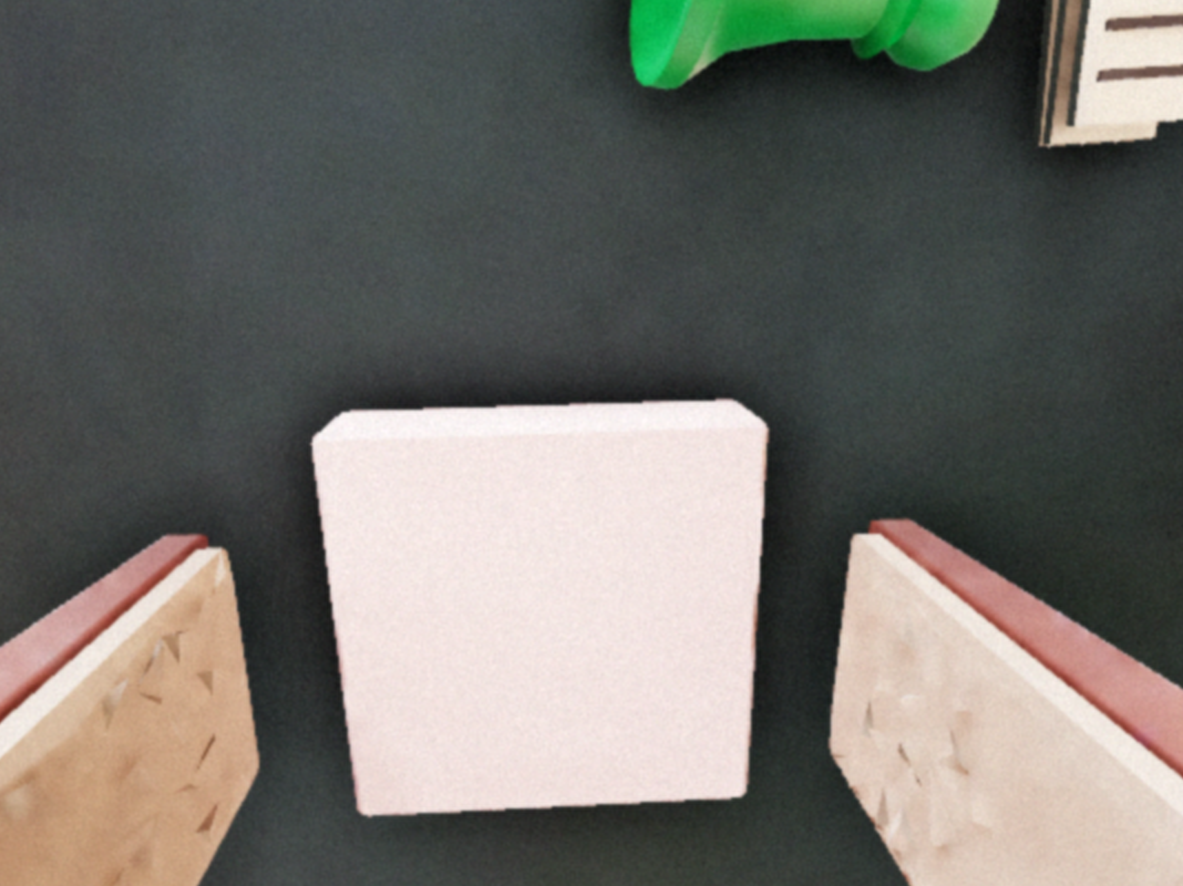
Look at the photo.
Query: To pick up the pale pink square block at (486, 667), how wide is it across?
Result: 38 mm
